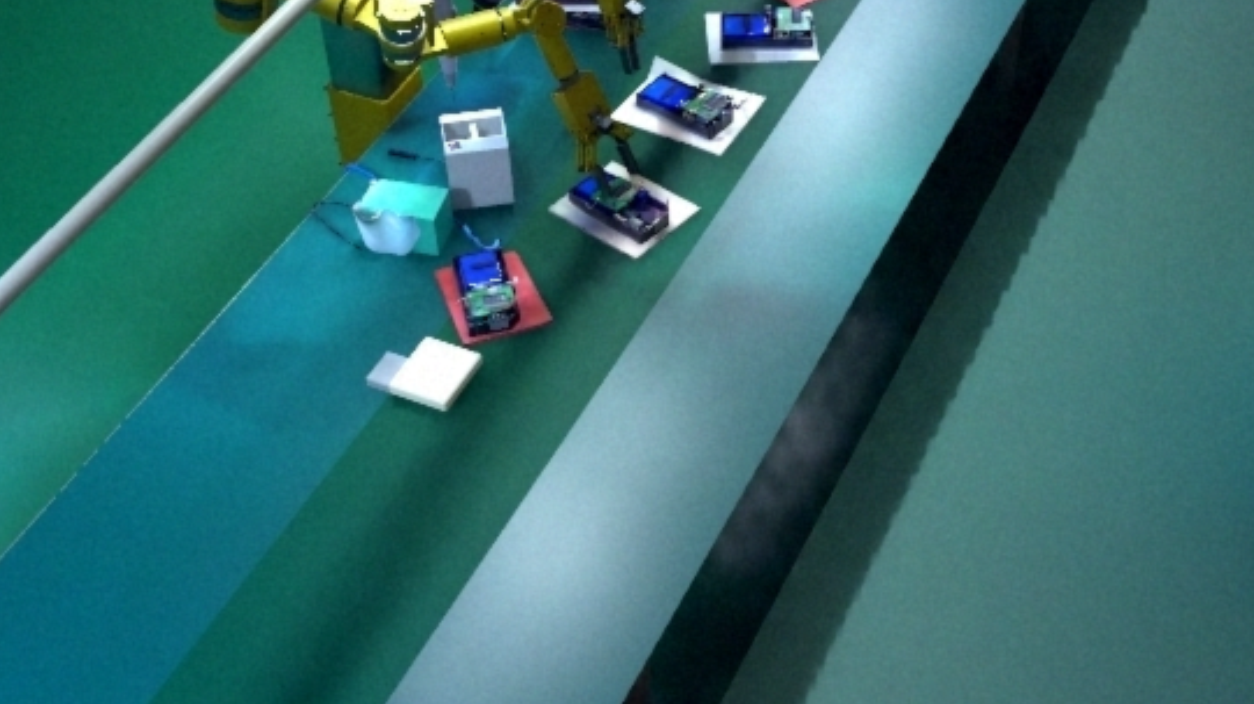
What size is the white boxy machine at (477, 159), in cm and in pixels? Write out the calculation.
Physical size ≈ 18.5 cm
Edge pixels: (470, 111), (484, 206)
Size in the image = √((484 − 470)² + (206 − 111)²) = 96 px
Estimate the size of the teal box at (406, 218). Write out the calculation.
Physical size ≈ 20.2 cm
Edge pixels: (353, 212), (454, 225)
Size in the image = √((454 − 353)² + (225 − 212)²) = 102 px
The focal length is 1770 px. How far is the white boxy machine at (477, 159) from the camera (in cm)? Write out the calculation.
Distance = focal length × physical size / size in the image = 1770 × 18.5 / 96 = 341.1 cm
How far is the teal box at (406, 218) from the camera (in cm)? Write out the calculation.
Distance = focal length × physical size / size in the image = 1770 × 20.2 / 102 = 350.5 cm
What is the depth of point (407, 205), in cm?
340.5
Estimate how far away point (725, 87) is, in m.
3.76
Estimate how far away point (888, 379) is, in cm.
426.5
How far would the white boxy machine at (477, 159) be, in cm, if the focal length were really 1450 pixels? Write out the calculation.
Distance = focal length × physical size / size in the image = 1450 × 18.5 / 96 = 279.4 cm
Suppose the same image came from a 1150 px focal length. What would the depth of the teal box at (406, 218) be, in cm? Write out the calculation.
Distance = focal length × physical size / size in the image = 1150 × 20.2 / 102 = 227.7 cm
